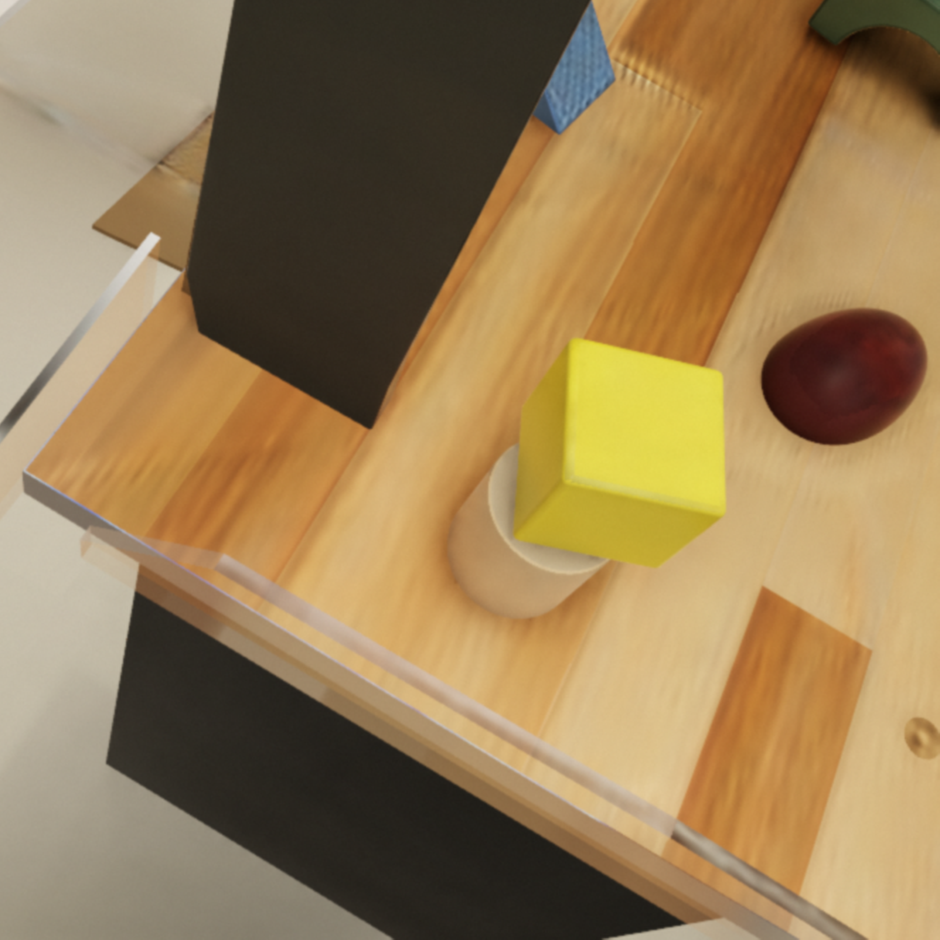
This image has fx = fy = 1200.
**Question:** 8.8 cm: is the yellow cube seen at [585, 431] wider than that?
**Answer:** No.

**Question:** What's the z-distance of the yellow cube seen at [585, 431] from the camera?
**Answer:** 20 cm.

